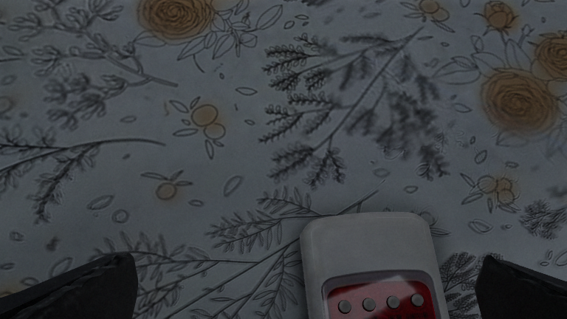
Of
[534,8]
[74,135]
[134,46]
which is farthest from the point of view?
[534,8]

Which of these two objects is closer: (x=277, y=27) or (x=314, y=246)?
(x=314, y=246)

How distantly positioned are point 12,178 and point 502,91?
0.238 m

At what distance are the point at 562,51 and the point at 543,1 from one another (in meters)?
0.034

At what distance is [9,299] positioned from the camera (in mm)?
96

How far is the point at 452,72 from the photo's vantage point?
303 millimetres

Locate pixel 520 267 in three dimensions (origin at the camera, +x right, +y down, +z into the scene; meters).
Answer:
(0.052, 0.024, 0.129)

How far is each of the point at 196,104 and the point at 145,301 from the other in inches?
3.78

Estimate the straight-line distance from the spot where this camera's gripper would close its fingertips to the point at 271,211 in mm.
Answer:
123

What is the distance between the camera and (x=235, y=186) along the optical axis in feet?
0.873

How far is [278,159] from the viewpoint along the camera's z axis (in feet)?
0.897

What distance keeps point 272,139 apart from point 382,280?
0.085 m

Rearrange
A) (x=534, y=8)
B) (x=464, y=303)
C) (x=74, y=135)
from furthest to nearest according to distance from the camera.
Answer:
(x=534, y=8)
(x=74, y=135)
(x=464, y=303)

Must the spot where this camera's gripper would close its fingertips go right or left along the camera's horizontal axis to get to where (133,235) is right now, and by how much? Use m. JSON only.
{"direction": "left", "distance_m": 0.070}

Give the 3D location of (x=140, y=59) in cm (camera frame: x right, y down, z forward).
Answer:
(-7.1, -5.0, 29.3)

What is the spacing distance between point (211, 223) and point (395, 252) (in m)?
0.080

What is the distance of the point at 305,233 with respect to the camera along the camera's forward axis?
24.2cm

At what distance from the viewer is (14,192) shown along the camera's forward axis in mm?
257

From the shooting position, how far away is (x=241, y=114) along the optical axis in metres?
0.283

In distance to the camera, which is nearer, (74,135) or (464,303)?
(464,303)

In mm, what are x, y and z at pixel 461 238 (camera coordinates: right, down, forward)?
(79, 35, 263)

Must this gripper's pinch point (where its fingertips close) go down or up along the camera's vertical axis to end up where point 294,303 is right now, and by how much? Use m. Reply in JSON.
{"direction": "down", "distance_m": 0.039}

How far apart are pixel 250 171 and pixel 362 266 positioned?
0.069 metres

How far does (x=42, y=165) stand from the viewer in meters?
0.264

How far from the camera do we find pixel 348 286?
0.232 meters

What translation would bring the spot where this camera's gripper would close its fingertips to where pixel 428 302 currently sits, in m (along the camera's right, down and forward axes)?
(0.051, 0.036, 0.091)
